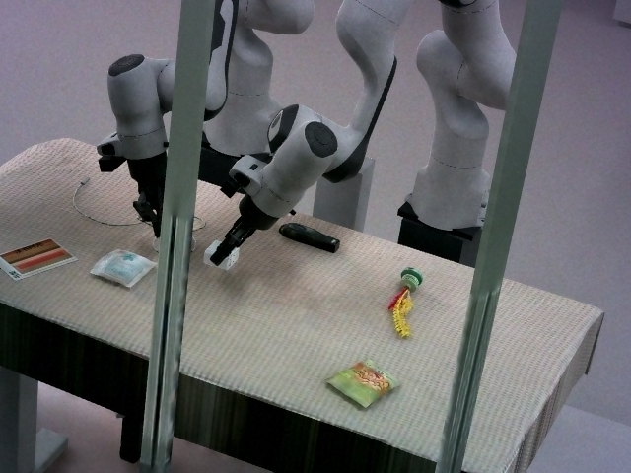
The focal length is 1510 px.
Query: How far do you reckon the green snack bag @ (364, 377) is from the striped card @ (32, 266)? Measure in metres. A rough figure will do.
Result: In the real scene, the green snack bag @ (364, 377) and the striped card @ (32, 266) are separated by 0.7 meters, point to point.
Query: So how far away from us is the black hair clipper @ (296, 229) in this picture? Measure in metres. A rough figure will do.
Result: Seen from the camera, the black hair clipper @ (296, 229) lies at a depth of 3.0 meters.
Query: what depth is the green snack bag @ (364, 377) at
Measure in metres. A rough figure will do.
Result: The distance from the camera to the green snack bag @ (364, 377) comes out to 2.6 meters.
